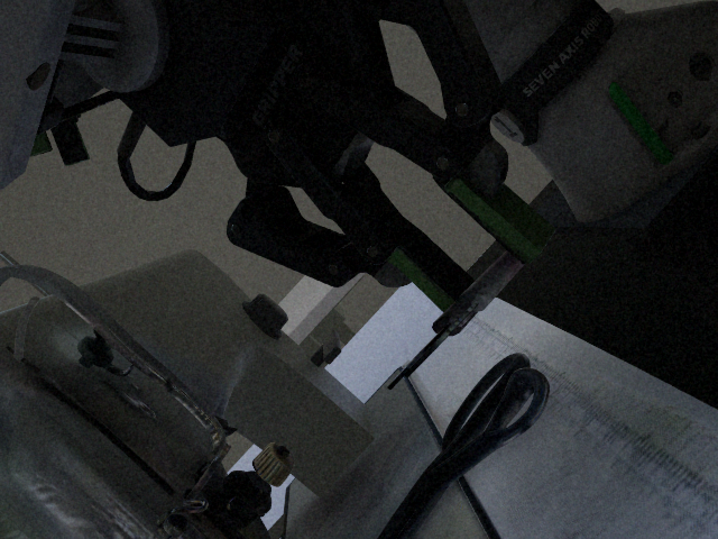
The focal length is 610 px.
depth of the ridged knob at (265,466)
Tell me briefly.
=> Roughly 25.7cm.
Say the depth of the black knob at (272,327). Tell me briefly.
=> 57.3cm, roughly.
Where along the depth axis is the point at (217,399), counting from the camera? Tell me briefly.
=> 34.9cm or so.
Depth comparison between the point at (715,113) and the black scissors at (482,426): which is farther? Tell me briefly.
=> Probably the point at (715,113).
distance from camera to the point at (342,171)? Tell me briefly.
=> It's 23.1cm away.
What's the camera depth reading for the point at (478,284)? Tell me briefly.
=> Somewhere near 19.0cm.
